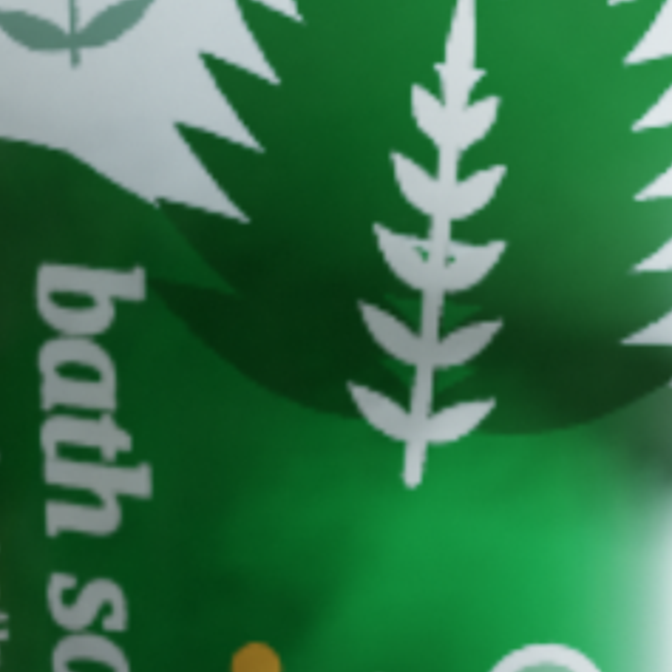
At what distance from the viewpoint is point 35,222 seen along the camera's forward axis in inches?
3.42

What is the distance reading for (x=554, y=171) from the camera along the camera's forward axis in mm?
86

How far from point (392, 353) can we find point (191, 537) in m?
0.014

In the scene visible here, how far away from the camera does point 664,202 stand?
3.40 inches

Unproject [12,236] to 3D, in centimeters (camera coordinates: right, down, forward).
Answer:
(-1.7, -0.5, 8.7)

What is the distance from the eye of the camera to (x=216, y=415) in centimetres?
8.6

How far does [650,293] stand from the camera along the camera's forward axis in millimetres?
87

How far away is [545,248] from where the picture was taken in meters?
0.086

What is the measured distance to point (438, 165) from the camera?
8.6cm

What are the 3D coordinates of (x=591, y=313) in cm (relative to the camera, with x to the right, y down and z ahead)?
(1.3, -0.1, 8.6)

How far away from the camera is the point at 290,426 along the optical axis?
0.086 metres

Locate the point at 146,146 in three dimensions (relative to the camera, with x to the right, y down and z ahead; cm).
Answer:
(-1.0, -1.0, 8.6)

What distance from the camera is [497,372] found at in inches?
3.39
